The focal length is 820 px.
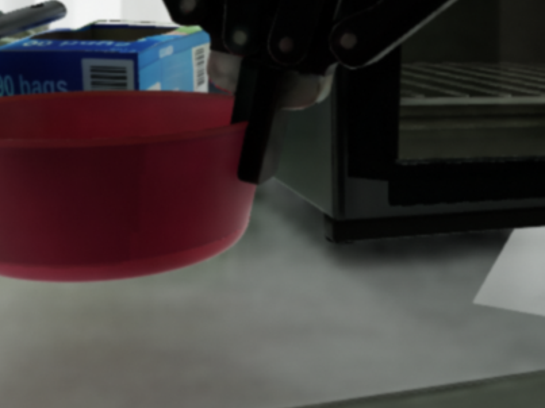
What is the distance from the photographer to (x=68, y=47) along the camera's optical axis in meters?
0.637

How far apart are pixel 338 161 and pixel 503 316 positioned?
0.101 m

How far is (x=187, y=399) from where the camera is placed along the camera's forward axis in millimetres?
262

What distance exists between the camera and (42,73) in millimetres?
638

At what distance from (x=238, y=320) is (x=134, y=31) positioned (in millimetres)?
550

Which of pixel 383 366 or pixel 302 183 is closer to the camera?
pixel 383 366

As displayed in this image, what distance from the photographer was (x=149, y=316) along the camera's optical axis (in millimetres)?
324

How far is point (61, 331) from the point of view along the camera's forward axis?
308 millimetres

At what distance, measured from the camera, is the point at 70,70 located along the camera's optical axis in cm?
63.3

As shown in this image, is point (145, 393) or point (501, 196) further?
point (501, 196)

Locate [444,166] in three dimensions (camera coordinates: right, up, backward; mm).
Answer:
(85, 18, -401)

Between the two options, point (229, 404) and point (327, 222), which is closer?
point (229, 404)

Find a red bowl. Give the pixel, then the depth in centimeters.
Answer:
(49, 161), 22.3 centimeters

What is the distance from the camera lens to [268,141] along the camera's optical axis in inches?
9.89

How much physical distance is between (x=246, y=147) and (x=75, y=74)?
1.367 ft

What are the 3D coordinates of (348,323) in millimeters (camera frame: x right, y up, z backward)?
(30, -47, -324)

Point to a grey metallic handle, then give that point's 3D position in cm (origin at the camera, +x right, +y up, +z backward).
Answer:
[33, 16], at (-17.9, 14.0, -61.0)

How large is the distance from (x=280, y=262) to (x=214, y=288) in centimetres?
4.7

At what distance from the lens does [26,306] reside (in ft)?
1.085
